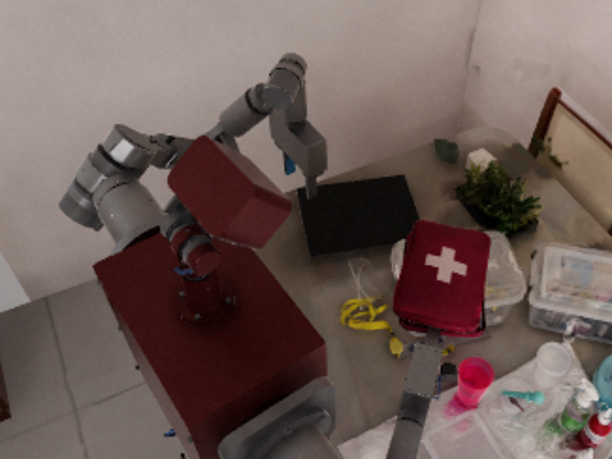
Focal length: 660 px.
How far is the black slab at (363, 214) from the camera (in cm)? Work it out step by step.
Physical size ~ 26.7 cm
Opposite edges: (303, 224), (416, 207)
Size in pixels = sqrt((416 - 303)**2 + (224 - 207)**2) = 114 px
Distance from the camera = focal length * physical size / size in pixels = 660 * 26.7 / 114 = 154.6 cm
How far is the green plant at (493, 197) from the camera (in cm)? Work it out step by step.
Physical size ~ 19.9 cm
Opposite edges: (463, 183), (538, 220)
Size in pixels = sqrt((538 - 463)**2 + (220 - 183)**2) = 84 px
Distance from the camera = focal length * physical size / size in pixels = 660 * 19.9 / 84 = 156.4 cm
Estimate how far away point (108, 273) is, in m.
0.814
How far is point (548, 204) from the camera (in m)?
1.625
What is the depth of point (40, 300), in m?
2.230
